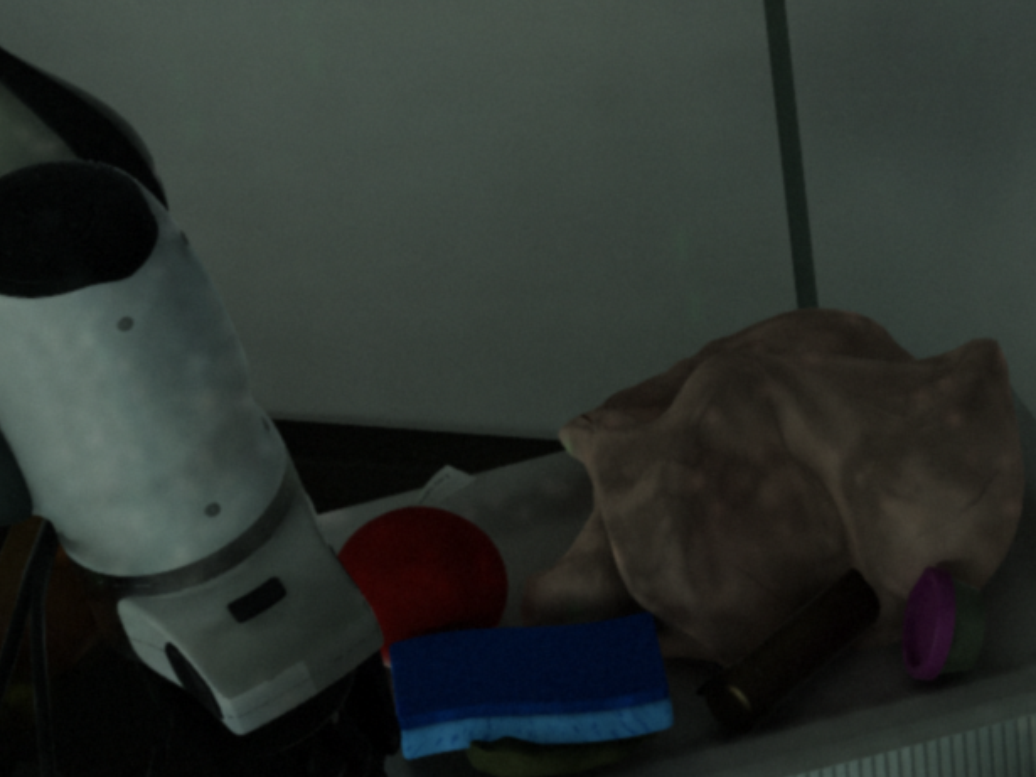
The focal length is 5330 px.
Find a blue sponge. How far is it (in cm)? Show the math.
Pixel: (600, 691)
Endpoints: (396, 698), (665, 672)
Size in the image = √((665 - 396)² + (698 - 672)²) = 270 px
Actual size ≈ 10.9 cm
Depth = focal length × actual size / size in the image = 5330 × 10.9 / 270 = 215.2 cm
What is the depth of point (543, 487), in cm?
234.2
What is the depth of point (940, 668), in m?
2.173
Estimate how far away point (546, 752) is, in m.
2.143
